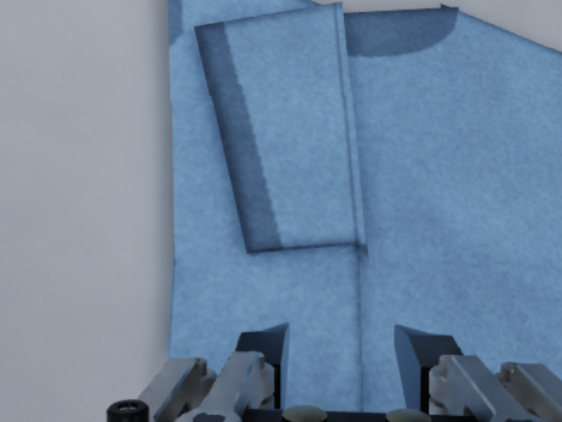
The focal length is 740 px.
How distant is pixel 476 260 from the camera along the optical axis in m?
0.38

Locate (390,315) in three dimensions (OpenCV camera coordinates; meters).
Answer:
(0.050, 0.048, 0.346)

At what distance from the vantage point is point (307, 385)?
0.32m

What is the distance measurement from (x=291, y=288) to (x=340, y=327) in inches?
1.11

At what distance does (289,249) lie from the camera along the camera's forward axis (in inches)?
12.87

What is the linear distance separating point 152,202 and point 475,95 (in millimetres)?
192

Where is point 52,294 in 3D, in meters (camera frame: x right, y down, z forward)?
(-0.089, 0.032, 0.295)

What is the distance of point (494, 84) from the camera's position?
1.355 feet

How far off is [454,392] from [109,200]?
0.20 meters

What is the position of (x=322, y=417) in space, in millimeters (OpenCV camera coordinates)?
(8, 38, 139)

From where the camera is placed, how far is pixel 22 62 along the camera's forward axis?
0.31 m

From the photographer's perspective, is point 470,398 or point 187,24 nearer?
point 470,398

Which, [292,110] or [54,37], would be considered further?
[292,110]

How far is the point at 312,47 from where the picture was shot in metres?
0.36

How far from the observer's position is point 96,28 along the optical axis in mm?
332

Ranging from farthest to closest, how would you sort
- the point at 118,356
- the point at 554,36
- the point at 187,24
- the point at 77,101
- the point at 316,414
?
the point at 554,36
the point at 187,24
the point at 77,101
the point at 118,356
the point at 316,414

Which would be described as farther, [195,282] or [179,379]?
[195,282]

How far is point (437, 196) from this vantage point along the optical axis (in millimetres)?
376

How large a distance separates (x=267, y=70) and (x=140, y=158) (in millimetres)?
73

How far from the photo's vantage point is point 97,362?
0.967ft

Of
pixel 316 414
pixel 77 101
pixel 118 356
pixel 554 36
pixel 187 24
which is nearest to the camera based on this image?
pixel 316 414

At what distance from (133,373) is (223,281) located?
5.1cm

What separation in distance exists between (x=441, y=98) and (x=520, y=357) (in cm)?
13.8
